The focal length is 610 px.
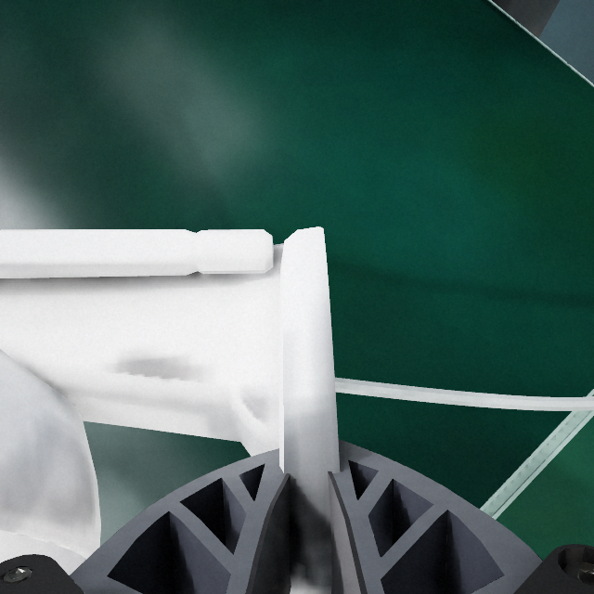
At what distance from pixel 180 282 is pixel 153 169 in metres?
0.13

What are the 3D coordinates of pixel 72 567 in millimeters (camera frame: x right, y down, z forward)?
(-57, 69, 153)

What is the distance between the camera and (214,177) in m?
0.26

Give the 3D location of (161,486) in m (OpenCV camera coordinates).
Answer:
(-0.051, 0.072, 0.229)

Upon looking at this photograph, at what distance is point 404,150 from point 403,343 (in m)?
0.08

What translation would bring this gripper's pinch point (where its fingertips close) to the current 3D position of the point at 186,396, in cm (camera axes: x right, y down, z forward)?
(-2.7, -1.2, 1.1)

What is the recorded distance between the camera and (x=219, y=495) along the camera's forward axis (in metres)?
0.10

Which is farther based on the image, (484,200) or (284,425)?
(484,200)

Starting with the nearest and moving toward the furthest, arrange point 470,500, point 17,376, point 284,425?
1. point 284,425
2. point 17,376
3. point 470,500

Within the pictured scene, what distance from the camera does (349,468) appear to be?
9.9 centimetres

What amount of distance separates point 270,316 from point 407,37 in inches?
7.29

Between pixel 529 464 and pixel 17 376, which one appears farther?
pixel 529 464

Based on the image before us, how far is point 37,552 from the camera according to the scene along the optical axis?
0.16m

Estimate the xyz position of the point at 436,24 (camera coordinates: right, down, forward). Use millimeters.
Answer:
(62, -120, 268)

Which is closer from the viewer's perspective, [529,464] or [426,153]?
[529,464]

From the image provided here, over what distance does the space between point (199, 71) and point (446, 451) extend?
0.19 meters

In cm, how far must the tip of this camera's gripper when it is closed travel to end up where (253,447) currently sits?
1.9

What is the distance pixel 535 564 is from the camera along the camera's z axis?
0.07m

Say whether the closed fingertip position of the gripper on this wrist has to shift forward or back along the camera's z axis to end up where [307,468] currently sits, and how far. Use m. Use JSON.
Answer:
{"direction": "back", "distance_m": 0.024}

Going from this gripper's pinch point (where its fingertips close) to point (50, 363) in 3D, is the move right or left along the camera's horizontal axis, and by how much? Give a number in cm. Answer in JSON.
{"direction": "left", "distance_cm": 5.7}

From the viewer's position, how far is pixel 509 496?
0.22 m

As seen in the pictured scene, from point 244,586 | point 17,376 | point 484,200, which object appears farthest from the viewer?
point 484,200

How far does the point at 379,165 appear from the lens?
0.25 m

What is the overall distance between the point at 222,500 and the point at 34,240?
0.255ft

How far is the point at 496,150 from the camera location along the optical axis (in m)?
0.25

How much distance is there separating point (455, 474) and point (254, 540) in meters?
0.17

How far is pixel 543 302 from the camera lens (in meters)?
0.24
